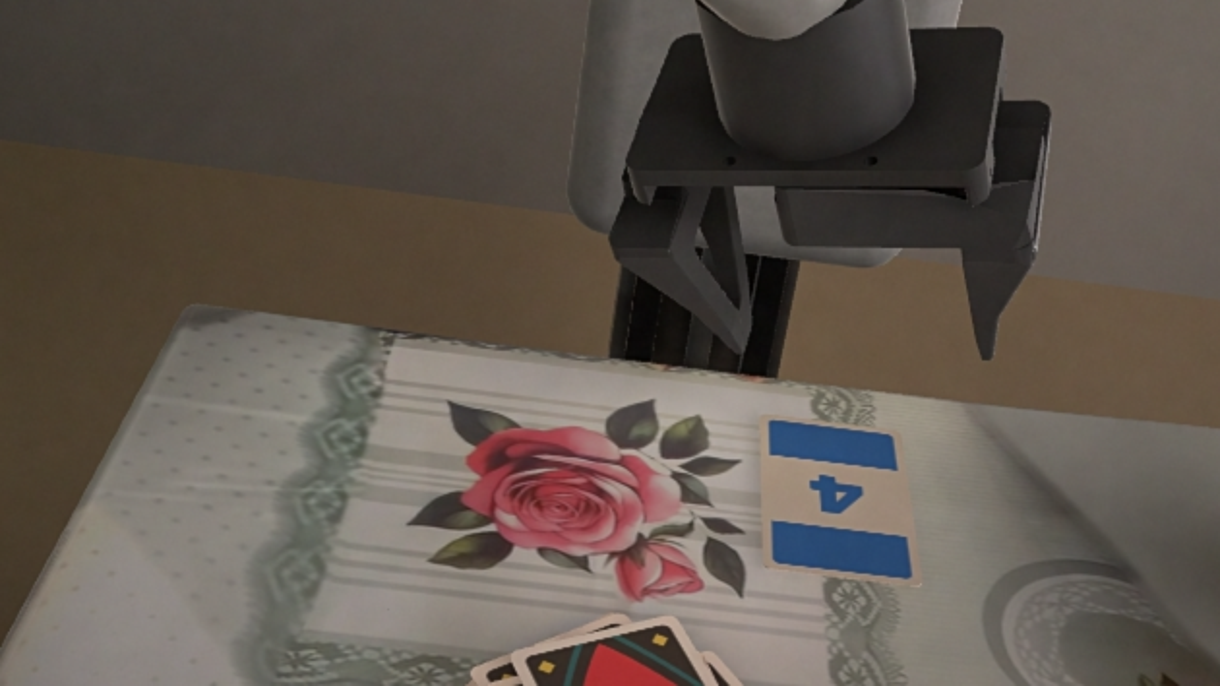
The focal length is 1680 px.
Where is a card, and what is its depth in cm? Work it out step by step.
Position in the image: (831, 493)
Edge pixels: (761, 500), (909, 500)
Span in pixels = 909 - 761 = 148 px
True span ≈ 5.4 cm
Distance = focal length · true span / span in pixels = 1680 · 5.4 / 148 = 61.3 cm
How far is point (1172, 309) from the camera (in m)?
2.39
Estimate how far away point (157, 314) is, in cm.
200.1
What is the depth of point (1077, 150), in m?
2.33
